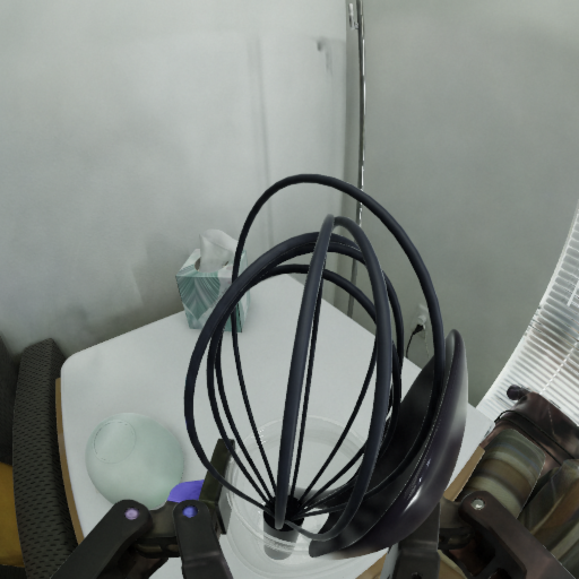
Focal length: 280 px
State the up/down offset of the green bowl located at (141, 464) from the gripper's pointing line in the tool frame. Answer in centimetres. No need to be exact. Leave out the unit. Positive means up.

-16

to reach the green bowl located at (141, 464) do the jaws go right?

nope

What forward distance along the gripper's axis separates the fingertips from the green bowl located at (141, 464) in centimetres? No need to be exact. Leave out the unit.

12

